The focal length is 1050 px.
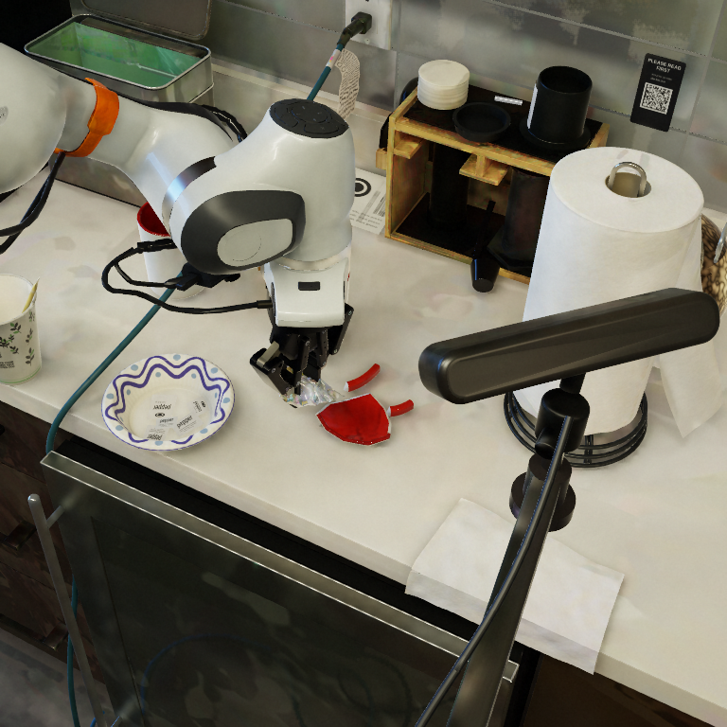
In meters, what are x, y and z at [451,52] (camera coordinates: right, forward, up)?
(0.118, 1.407, 0.418)

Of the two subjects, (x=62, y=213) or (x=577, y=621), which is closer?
(x=577, y=621)

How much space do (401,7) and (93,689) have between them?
1062mm

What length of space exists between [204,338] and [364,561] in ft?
1.22

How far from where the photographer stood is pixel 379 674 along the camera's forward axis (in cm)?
118.8

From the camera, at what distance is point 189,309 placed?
1.01m

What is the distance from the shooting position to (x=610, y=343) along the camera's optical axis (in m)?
0.56

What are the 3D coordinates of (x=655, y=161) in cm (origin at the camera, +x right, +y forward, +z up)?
(29.2, 104.9, 20.2)

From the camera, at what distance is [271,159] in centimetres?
88.8

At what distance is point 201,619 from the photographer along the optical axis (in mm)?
1310

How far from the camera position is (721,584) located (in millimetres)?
1085

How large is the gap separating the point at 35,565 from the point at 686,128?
113.2 centimetres

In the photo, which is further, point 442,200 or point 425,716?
point 442,200

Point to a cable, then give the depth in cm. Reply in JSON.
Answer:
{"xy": [84, 384], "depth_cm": 121.6}

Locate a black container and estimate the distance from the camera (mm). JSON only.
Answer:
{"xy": [568, 103], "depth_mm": 1246}

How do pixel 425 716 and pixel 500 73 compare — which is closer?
pixel 425 716

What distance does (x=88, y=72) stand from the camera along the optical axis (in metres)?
1.38

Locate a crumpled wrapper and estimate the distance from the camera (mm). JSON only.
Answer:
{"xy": [313, 394], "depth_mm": 1138}

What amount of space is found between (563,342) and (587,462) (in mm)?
659

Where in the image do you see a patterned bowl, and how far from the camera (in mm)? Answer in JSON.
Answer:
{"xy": [187, 370], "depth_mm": 1246}

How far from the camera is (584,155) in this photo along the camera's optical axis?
1.05 metres

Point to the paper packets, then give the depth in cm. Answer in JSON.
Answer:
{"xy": [164, 409], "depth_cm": 122.7}
